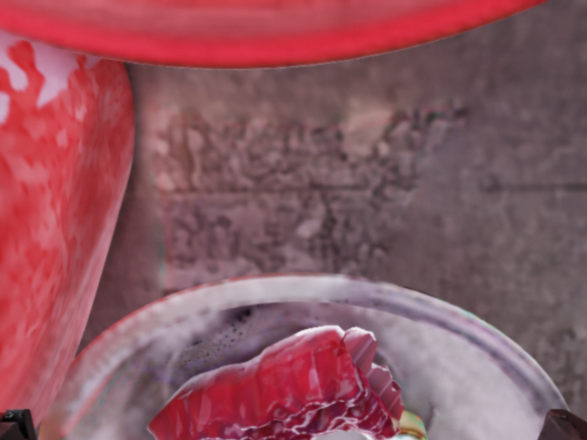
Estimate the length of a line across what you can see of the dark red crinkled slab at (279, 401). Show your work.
True size ≈ 17.7 cm
Endpoints: (151, 433), (390, 374)
Apparent size = sqrt((390 - 151)^2 + (433 - 374)^2) = 246 px
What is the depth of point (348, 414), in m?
0.391
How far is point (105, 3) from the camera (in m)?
0.173
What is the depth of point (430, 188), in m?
0.377
